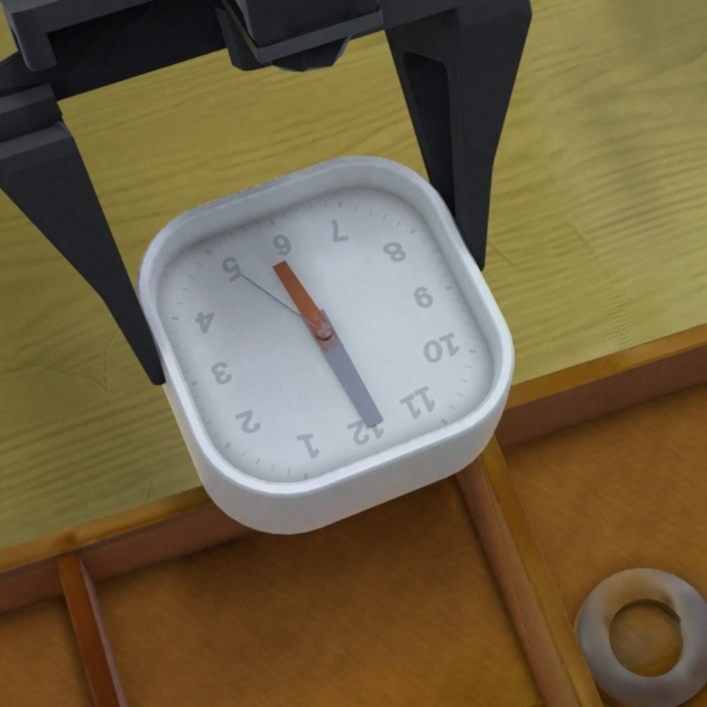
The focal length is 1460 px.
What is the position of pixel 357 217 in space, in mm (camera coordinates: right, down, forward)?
(1, -38, 405)

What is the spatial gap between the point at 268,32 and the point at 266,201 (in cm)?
13.1

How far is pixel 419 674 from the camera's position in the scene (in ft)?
1.529

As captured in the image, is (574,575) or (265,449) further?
(574,575)

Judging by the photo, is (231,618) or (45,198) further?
(231,618)

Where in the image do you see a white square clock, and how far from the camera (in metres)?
(335, 360), 0.387 metres

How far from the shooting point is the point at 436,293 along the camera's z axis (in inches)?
15.61

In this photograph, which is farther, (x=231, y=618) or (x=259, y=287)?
(x=231, y=618)

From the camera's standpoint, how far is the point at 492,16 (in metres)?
0.346

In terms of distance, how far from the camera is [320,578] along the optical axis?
47.7 centimetres

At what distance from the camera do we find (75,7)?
32.2 cm

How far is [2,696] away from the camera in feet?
1.504

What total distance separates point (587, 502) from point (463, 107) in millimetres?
179

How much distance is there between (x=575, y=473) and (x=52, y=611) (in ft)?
0.585

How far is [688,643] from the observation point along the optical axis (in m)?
0.466

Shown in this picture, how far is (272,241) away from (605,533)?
0.163 m

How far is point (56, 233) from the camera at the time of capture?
0.340 metres

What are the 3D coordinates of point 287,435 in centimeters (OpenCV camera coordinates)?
(-1.7, 2.1, 37.9)
